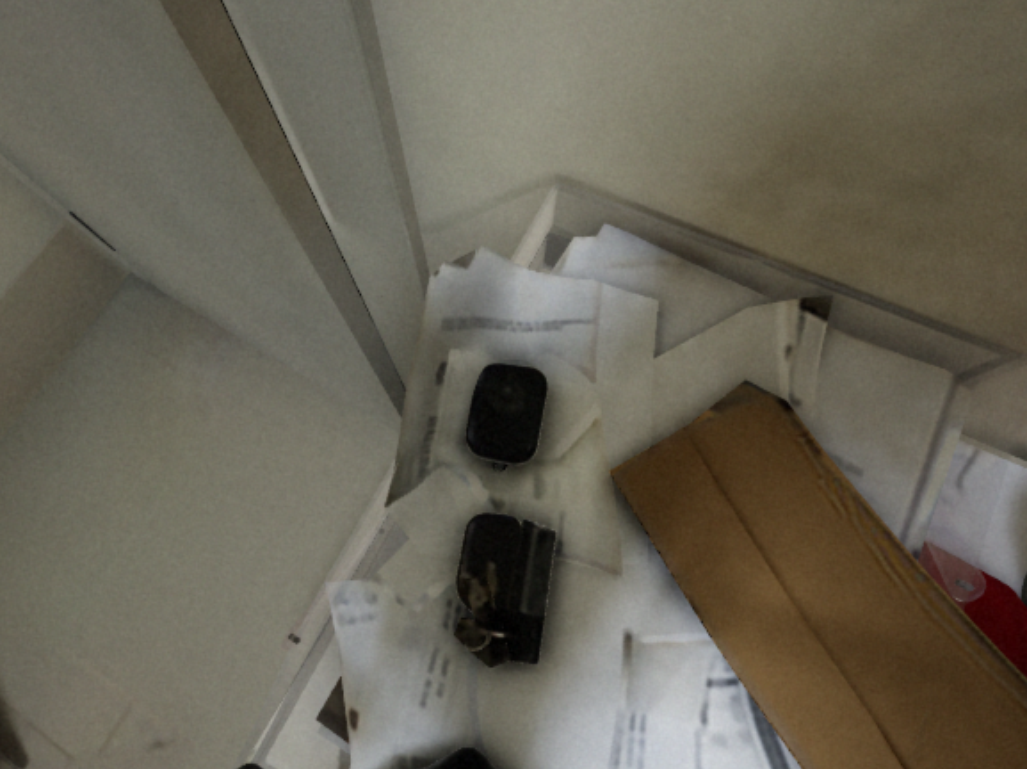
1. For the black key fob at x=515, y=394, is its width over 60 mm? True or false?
false
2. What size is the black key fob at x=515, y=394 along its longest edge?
about 60 mm
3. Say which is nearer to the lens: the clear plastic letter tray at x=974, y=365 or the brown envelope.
the brown envelope
